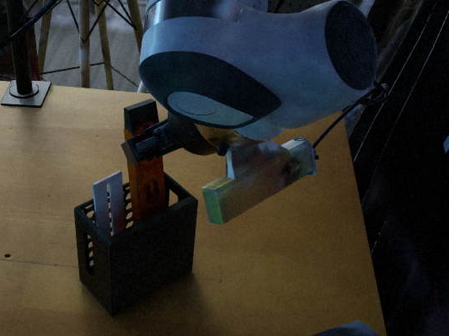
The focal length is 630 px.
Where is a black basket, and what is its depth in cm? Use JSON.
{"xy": [122, 278], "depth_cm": 77.7}
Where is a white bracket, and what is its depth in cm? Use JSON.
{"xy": [101, 214], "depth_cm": 77.7}
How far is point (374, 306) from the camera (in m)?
0.842
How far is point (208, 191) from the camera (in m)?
0.595
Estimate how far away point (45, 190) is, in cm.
99.3
